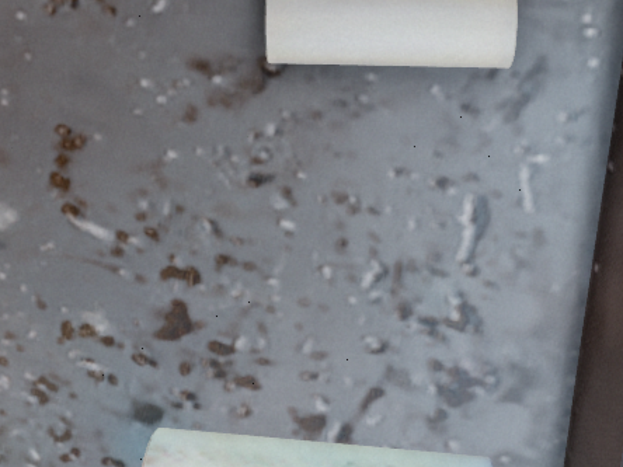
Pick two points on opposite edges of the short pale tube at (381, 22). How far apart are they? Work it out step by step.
True size ≈ 6.4 cm
Opposite edges: (265, 20), (517, 25)
Apparent size = √((517 - 265)² + (25 - 20)²) = 252 px
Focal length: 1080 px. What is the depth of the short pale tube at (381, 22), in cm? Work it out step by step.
Distance = focal length · true size / apparent size = 1080 · 6.4 / 252 = 27.4 cm
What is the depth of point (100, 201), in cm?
32.0
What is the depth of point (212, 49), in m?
0.301
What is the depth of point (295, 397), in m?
0.345
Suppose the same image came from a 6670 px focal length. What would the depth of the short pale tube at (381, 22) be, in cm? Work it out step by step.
Distance = focal length · true size / apparent size = 6670 · 6.4 / 252 = 169.4 cm
